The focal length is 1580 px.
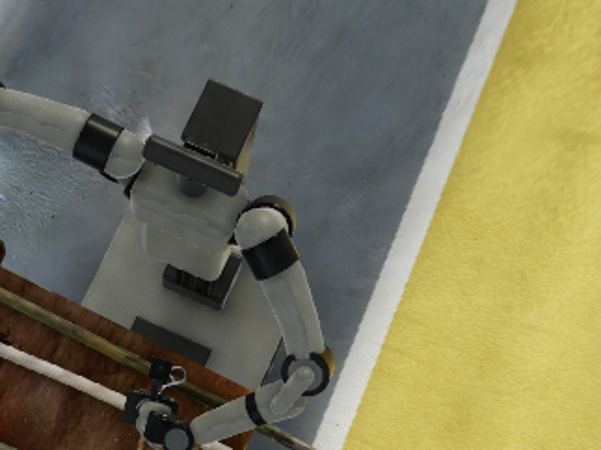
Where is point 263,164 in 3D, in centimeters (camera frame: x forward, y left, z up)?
(415.1, 9.7, 15.7)

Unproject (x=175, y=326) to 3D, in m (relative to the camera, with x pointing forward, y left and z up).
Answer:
(3.789, 0.299, -0.243)

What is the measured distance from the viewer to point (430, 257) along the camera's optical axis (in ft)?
13.511

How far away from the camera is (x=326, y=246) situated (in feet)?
13.446

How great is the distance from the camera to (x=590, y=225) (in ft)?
13.751

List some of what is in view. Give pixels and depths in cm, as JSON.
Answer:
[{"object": "long pale pole", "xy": [105, 395], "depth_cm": 318.7}]

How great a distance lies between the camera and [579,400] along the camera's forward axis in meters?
4.039

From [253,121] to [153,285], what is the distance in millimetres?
1042

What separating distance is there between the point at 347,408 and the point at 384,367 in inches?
5.69

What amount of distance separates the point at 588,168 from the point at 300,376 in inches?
67.23

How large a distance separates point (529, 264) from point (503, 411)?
39.9cm

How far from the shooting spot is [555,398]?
4.034 metres

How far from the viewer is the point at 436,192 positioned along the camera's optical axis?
164.41 inches

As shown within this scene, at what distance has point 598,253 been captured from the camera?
416.9 centimetres

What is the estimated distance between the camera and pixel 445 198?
4174mm
